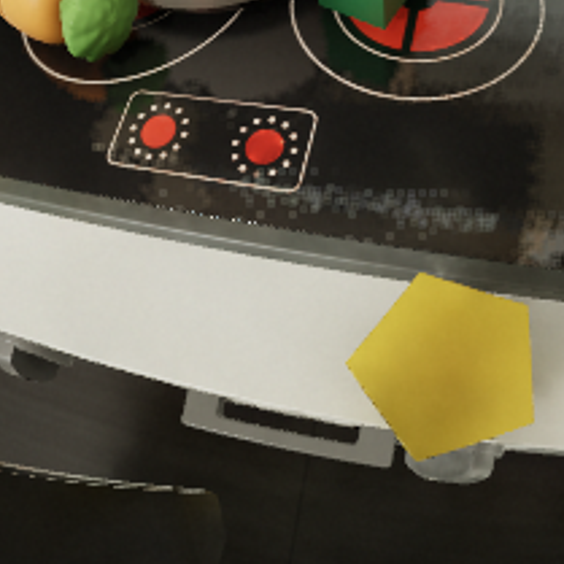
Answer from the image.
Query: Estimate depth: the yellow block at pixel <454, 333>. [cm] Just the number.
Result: 12.2
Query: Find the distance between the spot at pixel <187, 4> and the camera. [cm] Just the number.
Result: 19.1
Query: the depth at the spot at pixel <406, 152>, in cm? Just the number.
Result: 17.5
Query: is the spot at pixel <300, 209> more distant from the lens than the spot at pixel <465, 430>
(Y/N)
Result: Y
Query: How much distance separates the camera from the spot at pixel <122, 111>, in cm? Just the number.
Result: 19.8
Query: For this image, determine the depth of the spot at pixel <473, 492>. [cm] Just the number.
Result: 65.1
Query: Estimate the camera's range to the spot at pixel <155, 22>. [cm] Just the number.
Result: 20.8
